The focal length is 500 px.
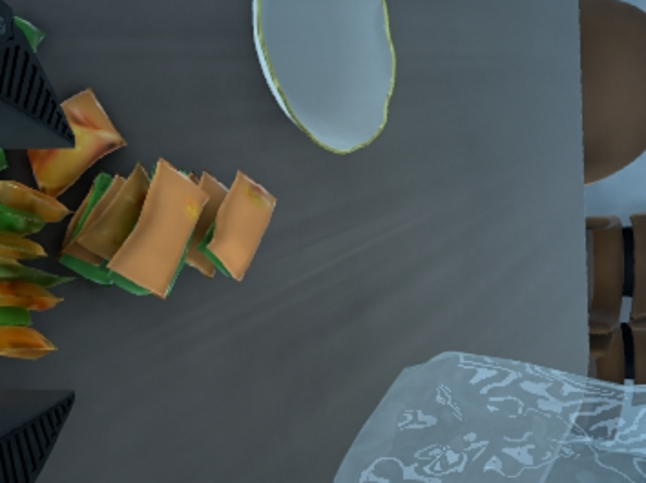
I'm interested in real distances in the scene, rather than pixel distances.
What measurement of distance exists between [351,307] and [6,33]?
32.8 cm

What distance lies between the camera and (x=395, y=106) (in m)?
0.480

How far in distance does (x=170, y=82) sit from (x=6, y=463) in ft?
0.707

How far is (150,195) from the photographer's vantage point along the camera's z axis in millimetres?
197

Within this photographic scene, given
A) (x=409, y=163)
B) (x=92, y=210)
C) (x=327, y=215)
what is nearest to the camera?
(x=92, y=210)

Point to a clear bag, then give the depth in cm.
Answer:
[561, 460], 31.9 cm

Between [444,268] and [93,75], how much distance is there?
41.9 cm

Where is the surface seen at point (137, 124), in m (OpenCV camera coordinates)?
(-0.101, -0.061, 0.261)

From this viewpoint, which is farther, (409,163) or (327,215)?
(409,163)

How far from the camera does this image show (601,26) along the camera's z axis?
148.9 centimetres

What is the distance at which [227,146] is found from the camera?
1.024 ft

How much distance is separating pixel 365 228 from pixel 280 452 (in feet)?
0.649

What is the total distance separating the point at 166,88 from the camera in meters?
0.277

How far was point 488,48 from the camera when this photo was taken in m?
0.663

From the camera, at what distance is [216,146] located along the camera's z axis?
1.000 feet

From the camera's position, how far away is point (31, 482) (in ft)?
0.451

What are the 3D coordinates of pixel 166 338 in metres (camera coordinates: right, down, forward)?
(-0.091, 0.056, 0.271)
